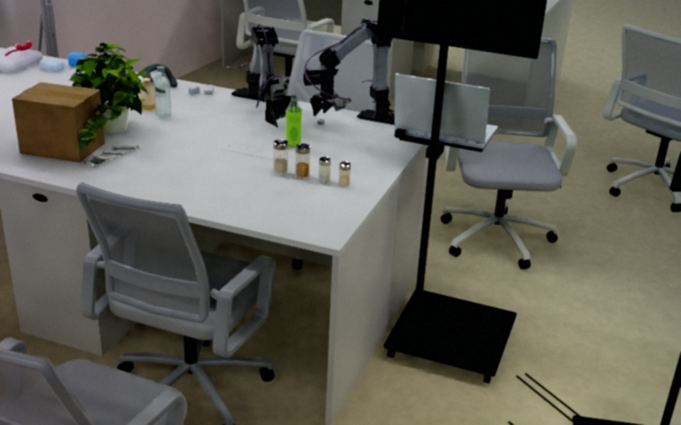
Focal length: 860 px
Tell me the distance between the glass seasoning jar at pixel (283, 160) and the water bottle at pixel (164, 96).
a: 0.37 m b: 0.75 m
b
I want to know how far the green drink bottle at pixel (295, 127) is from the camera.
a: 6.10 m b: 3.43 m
b
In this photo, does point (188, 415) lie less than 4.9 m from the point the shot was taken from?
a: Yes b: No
a
